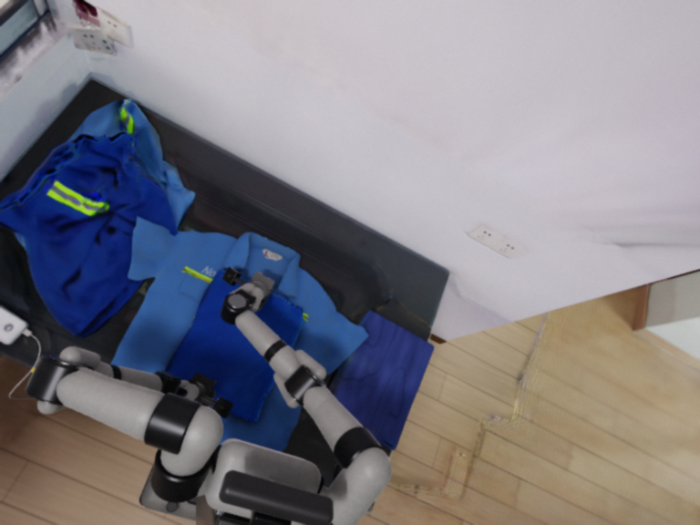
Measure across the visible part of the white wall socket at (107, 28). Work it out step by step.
Physical span ~ 16.9 cm
Edge pixels: (69, 22), (131, 33)
Span in pixels = sqrt((131 - 69)**2 + (33 - 22)**2) = 63 px
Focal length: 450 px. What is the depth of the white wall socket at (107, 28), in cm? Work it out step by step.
Depth = focal length * physical span / span in pixels = 450 * 16.9 / 63 = 120.7 cm
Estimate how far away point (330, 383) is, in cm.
142.8
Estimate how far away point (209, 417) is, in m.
0.754
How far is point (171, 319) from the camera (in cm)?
134.6
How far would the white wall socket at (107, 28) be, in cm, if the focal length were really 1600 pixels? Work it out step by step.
Depth = focal length * physical span / span in pixels = 1600 * 16.9 / 63 = 429.2 cm
